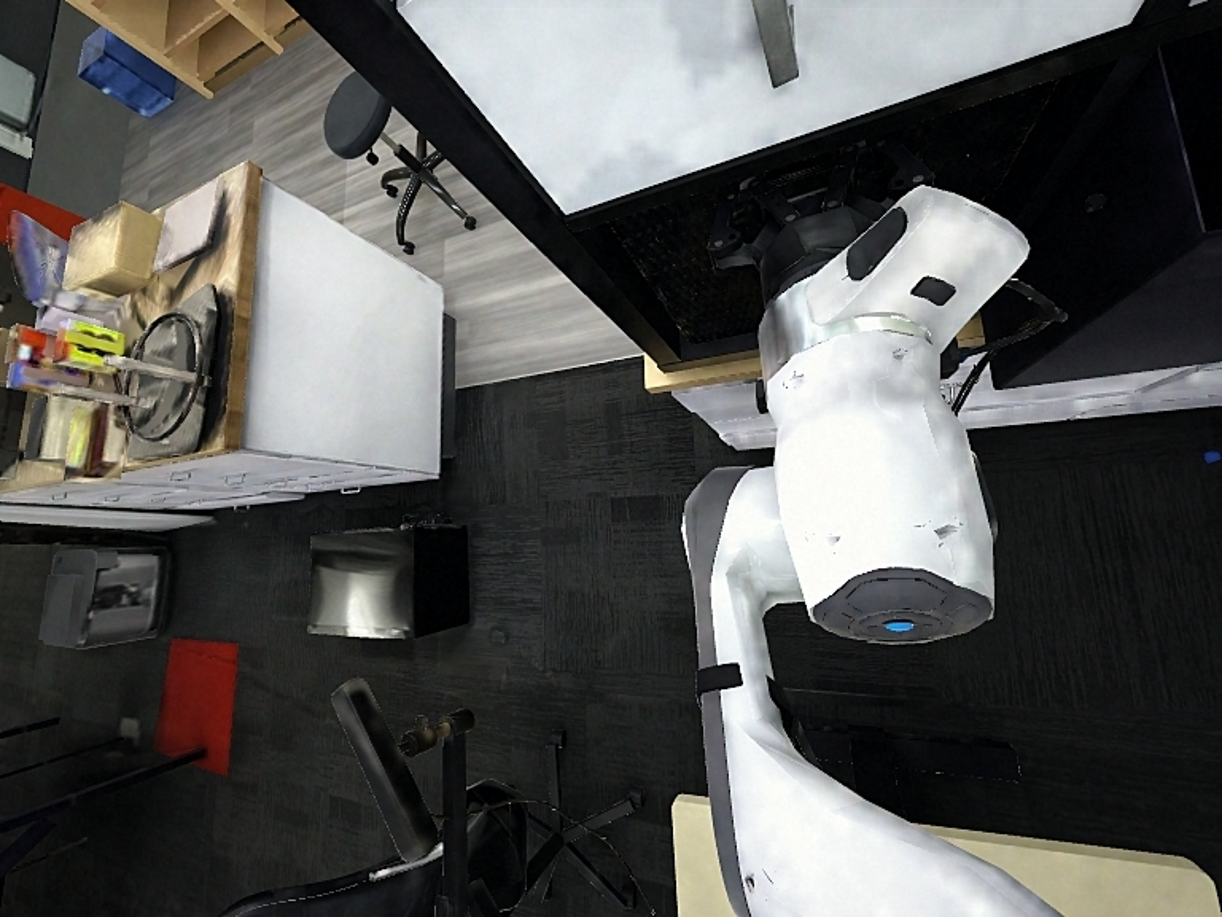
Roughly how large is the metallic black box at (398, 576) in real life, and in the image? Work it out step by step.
True size ≈ 59.6 cm
Opposite edges: (310, 579), (469, 574)
Size in pixels = √((469 − 310)² + (579 − 574)²) = 159 px
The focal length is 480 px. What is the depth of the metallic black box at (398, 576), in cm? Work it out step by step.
Distance = focal length × true size ÷ size in pixels = 480 × 59.6 ÷ 159 = 179.9 cm
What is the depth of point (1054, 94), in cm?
32.2
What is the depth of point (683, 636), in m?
1.52
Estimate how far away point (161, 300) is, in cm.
140.4
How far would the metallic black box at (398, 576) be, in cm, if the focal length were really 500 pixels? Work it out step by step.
Distance = focal length × true size ÷ size in pixels = 500 × 59.6 ÷ 159 = 187.4 cm
